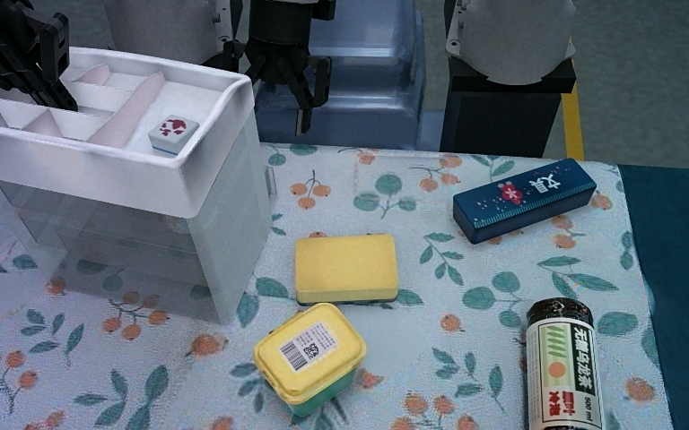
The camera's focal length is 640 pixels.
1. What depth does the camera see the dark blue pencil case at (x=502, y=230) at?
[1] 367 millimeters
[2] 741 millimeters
[2]
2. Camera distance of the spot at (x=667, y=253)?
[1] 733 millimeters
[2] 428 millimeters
[1]
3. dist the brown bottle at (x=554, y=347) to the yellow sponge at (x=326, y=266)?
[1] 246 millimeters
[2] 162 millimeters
[1]
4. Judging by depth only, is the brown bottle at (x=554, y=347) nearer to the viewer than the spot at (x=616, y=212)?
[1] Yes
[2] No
[1]
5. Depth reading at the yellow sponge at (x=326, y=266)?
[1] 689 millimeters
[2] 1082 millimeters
[1]
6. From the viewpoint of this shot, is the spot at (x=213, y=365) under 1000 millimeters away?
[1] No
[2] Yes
[2]
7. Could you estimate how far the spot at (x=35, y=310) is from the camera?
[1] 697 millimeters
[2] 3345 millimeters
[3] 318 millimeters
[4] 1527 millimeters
[1]
